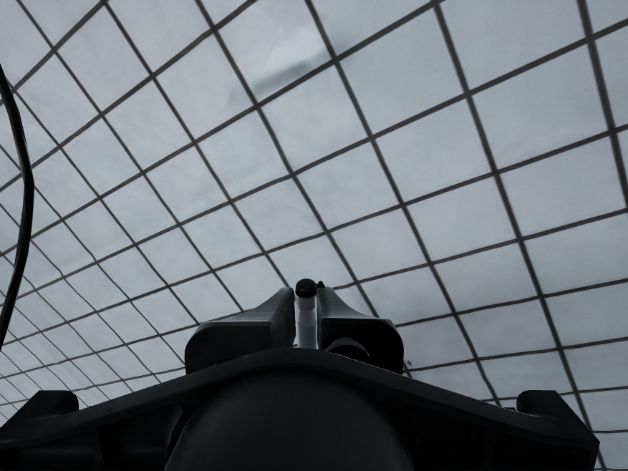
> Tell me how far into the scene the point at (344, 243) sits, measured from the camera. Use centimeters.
23.2
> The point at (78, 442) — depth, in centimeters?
9.9
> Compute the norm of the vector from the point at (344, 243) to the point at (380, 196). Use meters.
0.038
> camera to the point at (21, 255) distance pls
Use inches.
7.4
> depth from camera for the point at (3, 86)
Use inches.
6.6
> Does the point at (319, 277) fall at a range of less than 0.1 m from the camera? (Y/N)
N
